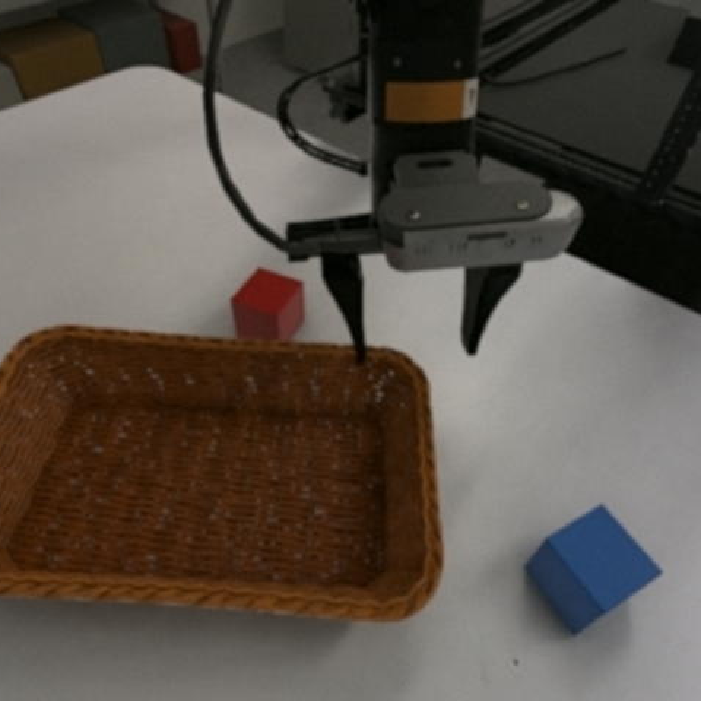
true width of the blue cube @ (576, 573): 0.067 meters.
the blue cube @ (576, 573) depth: 0.312 meters.
